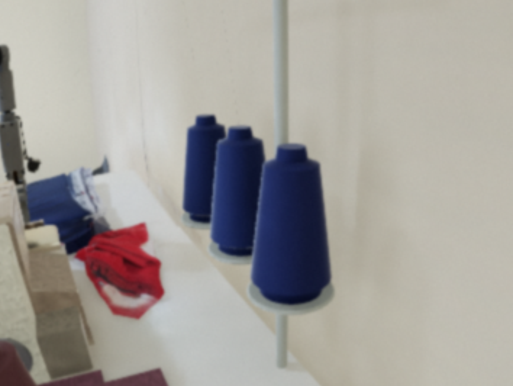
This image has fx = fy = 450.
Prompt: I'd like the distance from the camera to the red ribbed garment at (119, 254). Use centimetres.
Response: 75

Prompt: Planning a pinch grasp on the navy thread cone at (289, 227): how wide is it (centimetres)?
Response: 6

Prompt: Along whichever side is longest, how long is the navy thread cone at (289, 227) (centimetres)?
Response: 14

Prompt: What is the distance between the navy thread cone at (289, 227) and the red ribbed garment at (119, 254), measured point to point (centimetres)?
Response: 48

